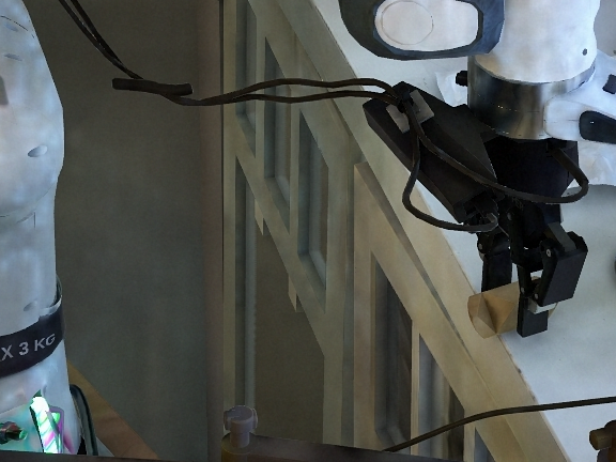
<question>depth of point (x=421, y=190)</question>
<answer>Approx. 2.46 meters.</answer>
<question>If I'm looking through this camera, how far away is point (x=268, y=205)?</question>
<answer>Approx. 3.06 meters.</answer>
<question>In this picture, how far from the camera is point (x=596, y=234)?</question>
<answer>Approx. 2.41 meters.</answer>
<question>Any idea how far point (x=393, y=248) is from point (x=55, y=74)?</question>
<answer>Approx. 0.75 meters.</answer>
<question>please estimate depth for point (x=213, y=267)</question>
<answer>Approx. 3.39 meters.</answer>
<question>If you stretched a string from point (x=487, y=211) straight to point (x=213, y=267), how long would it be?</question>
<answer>Approx. 1.28 meters.</answer>
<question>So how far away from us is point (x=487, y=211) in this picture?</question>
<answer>Approx. 2.12 meters.</answer>
